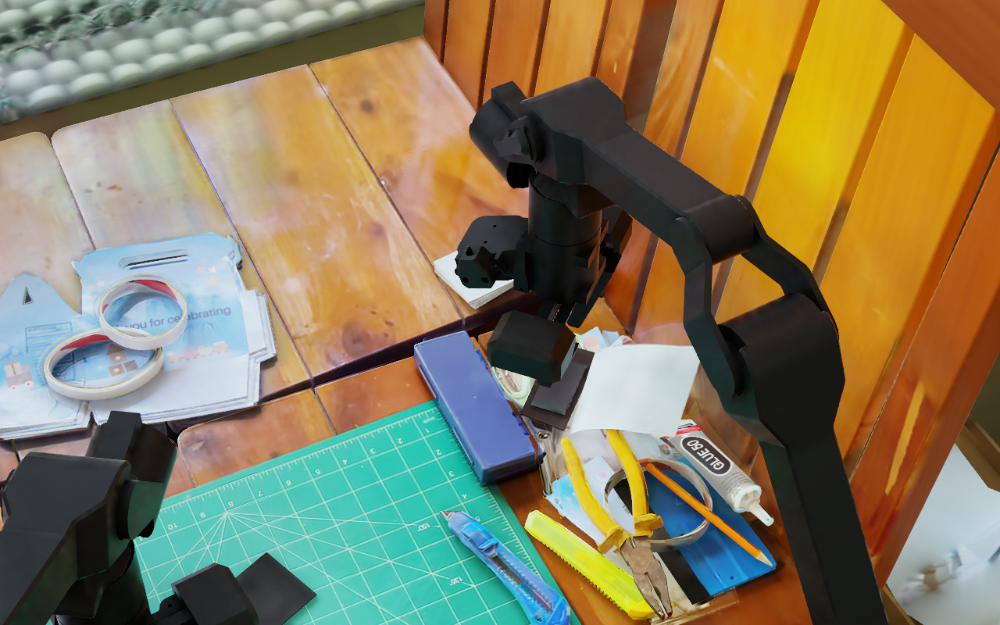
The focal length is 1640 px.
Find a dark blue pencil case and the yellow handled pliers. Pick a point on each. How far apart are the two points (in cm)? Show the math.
Dark blue pencil case: pixel (480, 398), depth ≈ 140.4 cm
Yellow handled pliers: pixel (648, 580), depth ≈ 128.2 cm
Gap across the image ≈ 19.0 cm
Depth gap = 140.4 - 128.2 = 12.2 cm
Distance = √(gap across the image² + depth gap²) = √(19.0² + 12.2²) = 22.6 cm
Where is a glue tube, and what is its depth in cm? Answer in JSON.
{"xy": [705, 462], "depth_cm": 135.6}
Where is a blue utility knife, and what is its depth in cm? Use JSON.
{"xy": [460, 523], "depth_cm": 132.8}
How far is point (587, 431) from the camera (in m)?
1.407
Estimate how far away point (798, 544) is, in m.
1.086
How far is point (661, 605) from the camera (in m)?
1.275
